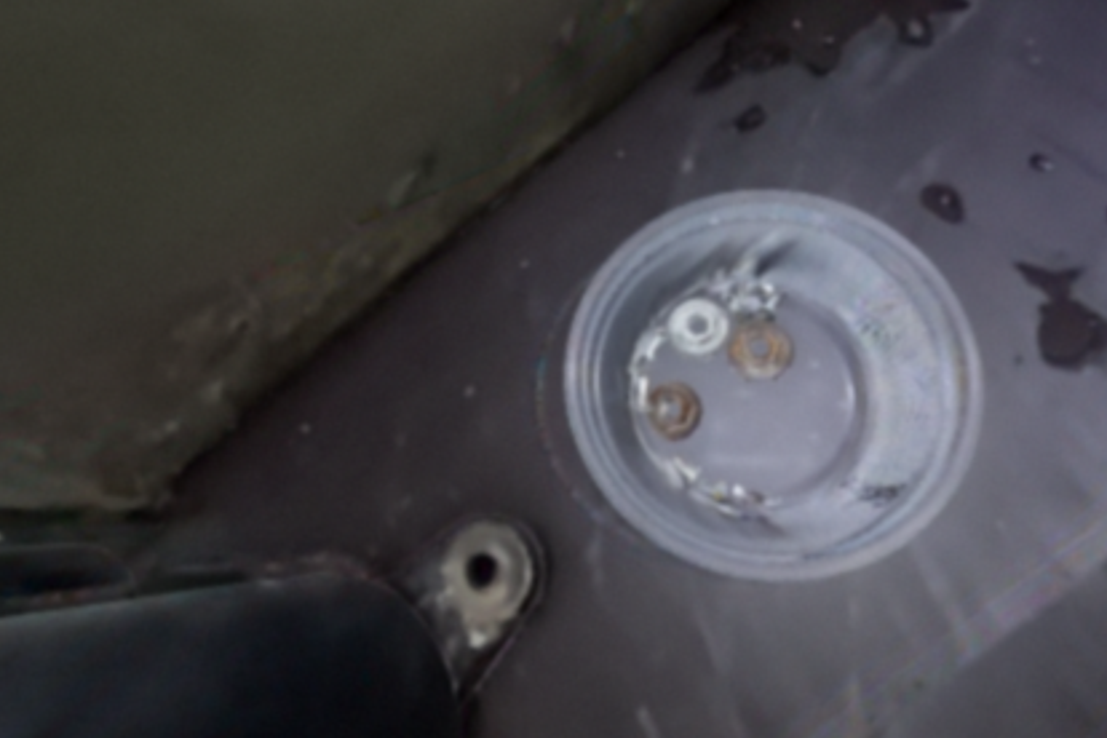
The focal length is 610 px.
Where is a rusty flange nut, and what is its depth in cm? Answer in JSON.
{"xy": [752, 332], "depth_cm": 20.6}
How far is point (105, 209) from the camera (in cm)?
15.6
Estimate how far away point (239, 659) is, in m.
0.124
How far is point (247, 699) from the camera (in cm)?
11.7
